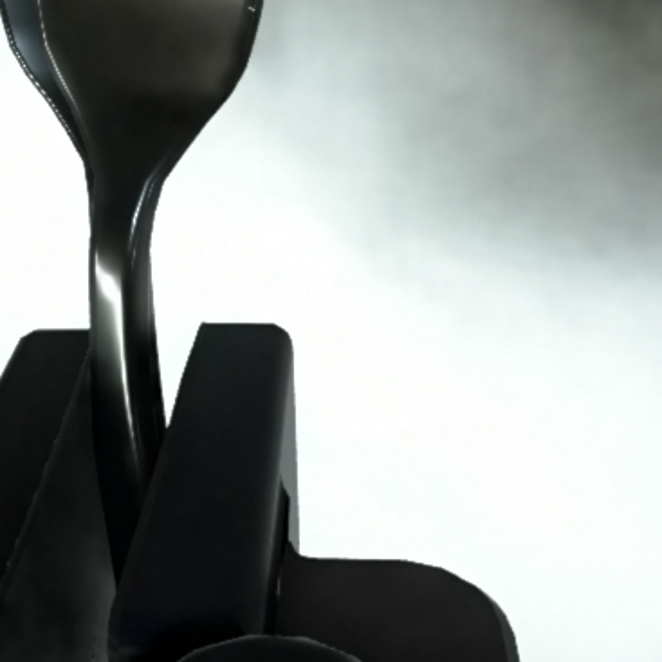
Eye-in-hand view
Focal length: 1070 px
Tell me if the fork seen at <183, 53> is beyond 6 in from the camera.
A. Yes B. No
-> B. No
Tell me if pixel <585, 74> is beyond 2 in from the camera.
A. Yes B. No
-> A. Yes
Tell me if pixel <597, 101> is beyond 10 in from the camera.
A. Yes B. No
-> B. No
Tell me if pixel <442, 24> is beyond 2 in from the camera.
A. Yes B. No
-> A. Yes
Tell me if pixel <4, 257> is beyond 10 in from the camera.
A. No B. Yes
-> A. No
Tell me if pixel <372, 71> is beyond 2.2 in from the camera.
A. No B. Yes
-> B. Yes
